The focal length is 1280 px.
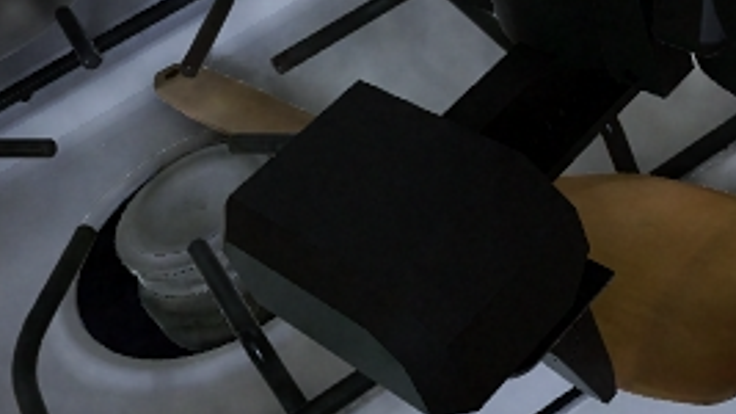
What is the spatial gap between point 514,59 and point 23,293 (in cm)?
28.4

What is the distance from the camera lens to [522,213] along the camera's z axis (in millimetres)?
213

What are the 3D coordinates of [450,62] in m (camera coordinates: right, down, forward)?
(0.031, -0.055, 0.483)

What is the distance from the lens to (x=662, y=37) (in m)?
0.21

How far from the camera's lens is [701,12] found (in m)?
0.20

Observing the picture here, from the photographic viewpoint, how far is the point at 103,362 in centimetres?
43.6

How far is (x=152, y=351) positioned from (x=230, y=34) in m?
0.13

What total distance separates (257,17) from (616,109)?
0.32m

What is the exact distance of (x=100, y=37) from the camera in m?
0.53

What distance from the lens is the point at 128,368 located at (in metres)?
0.43

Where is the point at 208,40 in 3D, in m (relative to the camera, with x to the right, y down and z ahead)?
(-0.055, -0.058, 0.455)

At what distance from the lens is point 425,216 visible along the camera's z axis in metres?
0.21

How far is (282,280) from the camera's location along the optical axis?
0.23 m

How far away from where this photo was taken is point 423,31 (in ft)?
1.65

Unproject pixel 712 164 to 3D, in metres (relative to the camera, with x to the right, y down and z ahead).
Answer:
(0.102, -0.012, 0.370)
